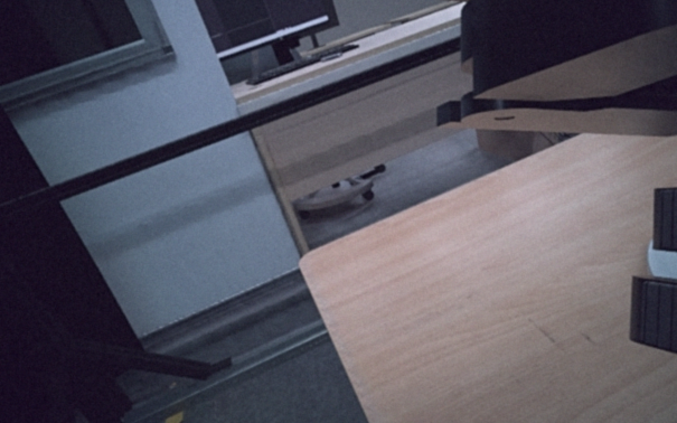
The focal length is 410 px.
Which lies at the greater depth: the point at (398, 209) or the point at (234, 144)? Reply in plain English.
Answer: The point at (398, 209) is the farther one.
camera to the point at (424, 367) distance pls
Reply in plain English.
Answer: I'd estimate 32 cm.
Need depth of the point at (29, 95) from the camera. Reply in plain English.
Answer: Close to 118 cm.
